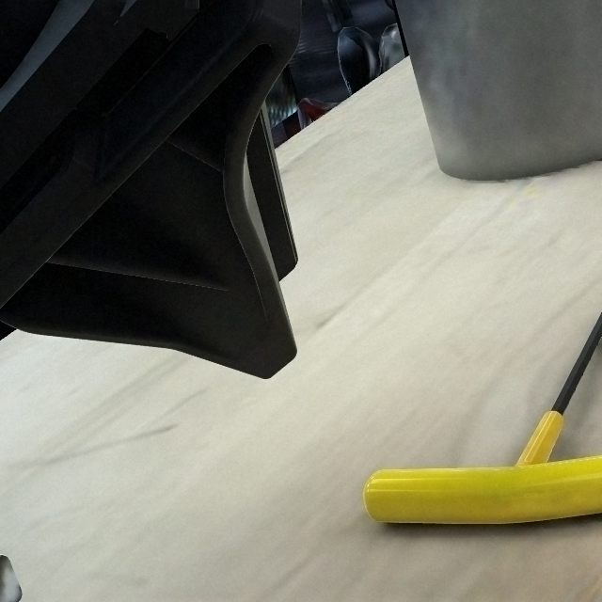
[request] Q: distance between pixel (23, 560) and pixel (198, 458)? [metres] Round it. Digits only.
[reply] 0.06
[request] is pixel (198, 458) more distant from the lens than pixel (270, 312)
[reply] Yes.
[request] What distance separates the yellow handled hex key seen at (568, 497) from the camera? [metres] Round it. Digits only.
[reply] 0.39
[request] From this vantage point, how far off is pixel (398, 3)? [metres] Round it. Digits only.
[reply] 0.66
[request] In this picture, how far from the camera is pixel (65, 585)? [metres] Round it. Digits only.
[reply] 0.44
